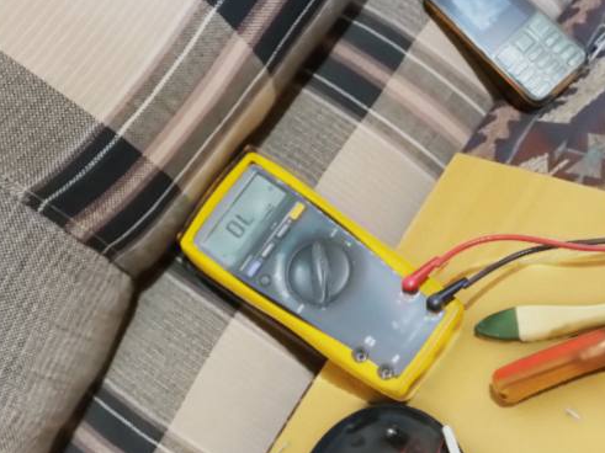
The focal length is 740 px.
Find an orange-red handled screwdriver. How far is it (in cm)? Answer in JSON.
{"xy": [551, 363], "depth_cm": 38.4}
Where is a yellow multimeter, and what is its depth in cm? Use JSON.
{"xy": [306, 280], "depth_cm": 45.3}
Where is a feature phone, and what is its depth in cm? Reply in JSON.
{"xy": [539, 73], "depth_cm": 50.0}
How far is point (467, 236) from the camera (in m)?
0.480
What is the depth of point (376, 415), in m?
0.451
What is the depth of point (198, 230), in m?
0.488
